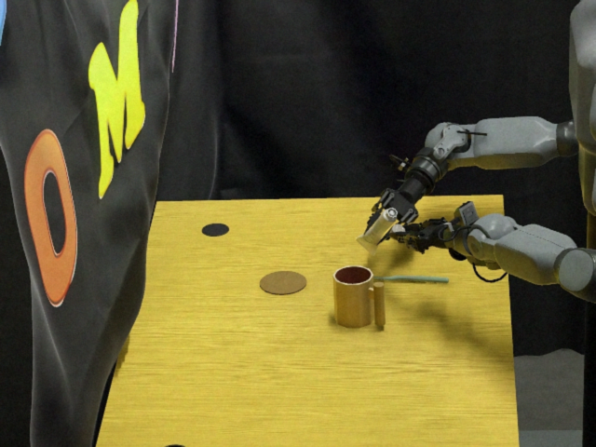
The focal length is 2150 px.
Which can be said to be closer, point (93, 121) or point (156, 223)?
point (93, 121)

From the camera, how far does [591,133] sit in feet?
13.119

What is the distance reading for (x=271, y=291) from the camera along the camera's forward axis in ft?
14.991

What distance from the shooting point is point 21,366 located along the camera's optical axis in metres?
5.782

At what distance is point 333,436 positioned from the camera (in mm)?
4069

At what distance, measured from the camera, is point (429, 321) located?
443.2cm

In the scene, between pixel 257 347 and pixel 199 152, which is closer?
pixel 257 347

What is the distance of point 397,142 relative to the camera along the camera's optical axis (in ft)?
17.638

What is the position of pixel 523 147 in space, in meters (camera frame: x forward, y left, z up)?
(4.628, -0.486, 0.163)

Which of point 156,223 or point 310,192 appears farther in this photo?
point 310,192

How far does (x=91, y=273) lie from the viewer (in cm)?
410.2

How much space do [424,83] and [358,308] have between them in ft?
3.575

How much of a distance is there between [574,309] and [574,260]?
5.819 feet

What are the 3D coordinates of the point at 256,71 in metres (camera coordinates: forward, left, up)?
(5.239, 0.101, 0.371)

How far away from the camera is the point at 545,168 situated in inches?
215.05

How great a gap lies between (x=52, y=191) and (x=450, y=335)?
947 mm

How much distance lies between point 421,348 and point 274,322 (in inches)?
12.77
